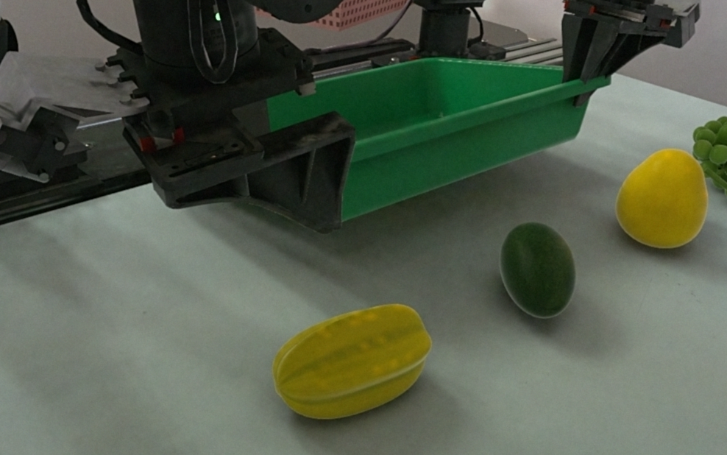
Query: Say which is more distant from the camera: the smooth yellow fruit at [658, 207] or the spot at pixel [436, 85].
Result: The spot at pixel [436, 85] is further.
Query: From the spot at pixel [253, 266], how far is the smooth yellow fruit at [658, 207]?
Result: They're about 33.9 cm apart.
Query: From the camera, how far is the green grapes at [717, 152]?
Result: I'd estimate 82.0 cm.
